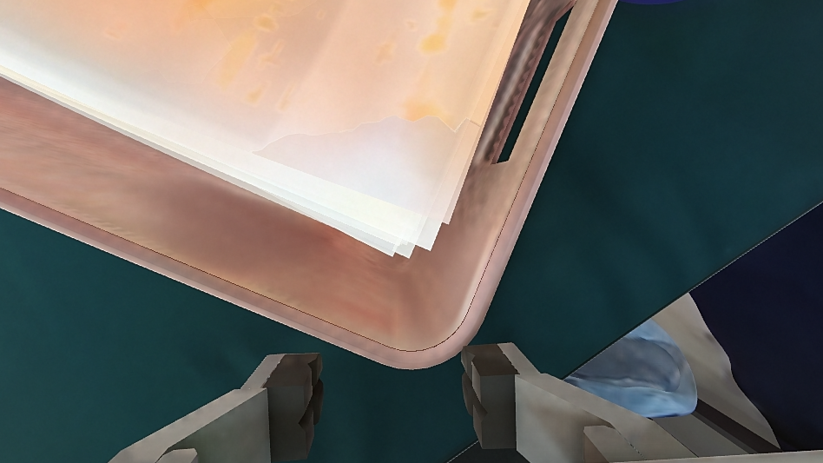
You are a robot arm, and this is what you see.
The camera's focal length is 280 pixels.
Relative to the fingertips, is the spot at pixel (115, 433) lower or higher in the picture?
Lower
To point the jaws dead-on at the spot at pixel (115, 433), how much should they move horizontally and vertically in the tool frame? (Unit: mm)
165 millimetres to the left; 89 millimetres down
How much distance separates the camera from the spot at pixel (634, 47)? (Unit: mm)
About 176 millimetres
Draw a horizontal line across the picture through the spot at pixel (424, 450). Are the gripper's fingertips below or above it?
Above
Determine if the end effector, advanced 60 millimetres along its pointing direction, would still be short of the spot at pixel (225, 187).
Yes
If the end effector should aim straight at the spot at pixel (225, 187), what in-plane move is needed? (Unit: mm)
94 millimetres to the left; 59 millimetres up
